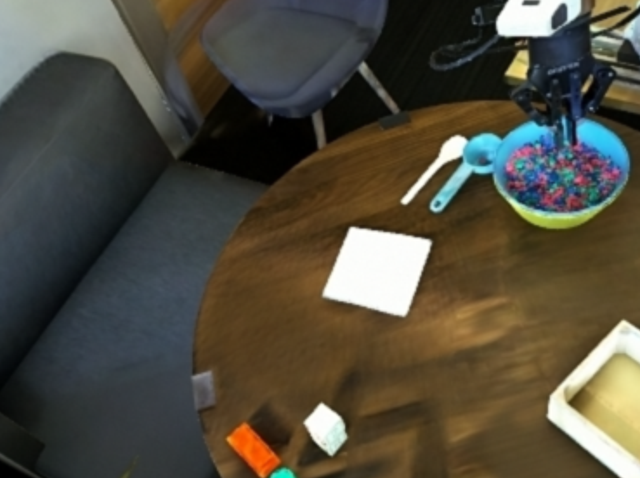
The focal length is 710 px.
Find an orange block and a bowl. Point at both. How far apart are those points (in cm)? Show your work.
Orange block: at (266, 465), depth ≈ 83.9 cm
Bowl: at (607, 148), depth ≈ 97.0 cm
Offset in the image plane ≈ 60.0 cm
Depth offset = 97.0 - 83.9 = 13.1 cm
Straight-line distance = √(offset in the image plane² + depth offset²) = √(60.0² + 13.1²) = 61.4 cm
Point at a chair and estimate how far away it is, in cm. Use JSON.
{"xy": [311, 40], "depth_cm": 229.0}
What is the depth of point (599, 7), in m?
1.538
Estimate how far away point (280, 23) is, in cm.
236.7
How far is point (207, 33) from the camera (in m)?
2.311
